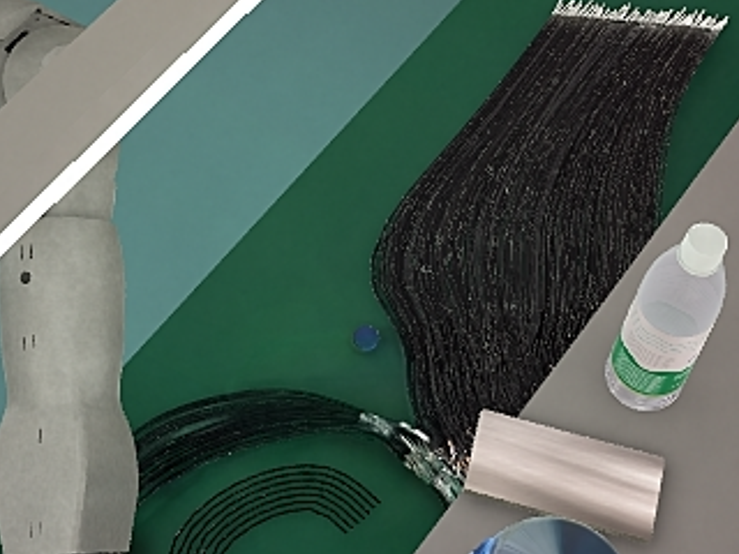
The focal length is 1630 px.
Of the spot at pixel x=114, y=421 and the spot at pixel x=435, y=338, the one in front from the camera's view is the spot at pixel x=114, y=421.
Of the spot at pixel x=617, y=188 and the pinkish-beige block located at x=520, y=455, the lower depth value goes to the pinkish-beige block located at x=520, y=455.
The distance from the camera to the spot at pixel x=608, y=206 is seven feet.
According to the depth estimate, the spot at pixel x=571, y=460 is four feet from the camera.
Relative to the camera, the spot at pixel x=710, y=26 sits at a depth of seven feet.
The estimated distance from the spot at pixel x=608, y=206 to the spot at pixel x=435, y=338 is one foot.
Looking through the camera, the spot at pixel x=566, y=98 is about seven feet away.
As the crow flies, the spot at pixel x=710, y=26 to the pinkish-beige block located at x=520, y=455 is three feet.
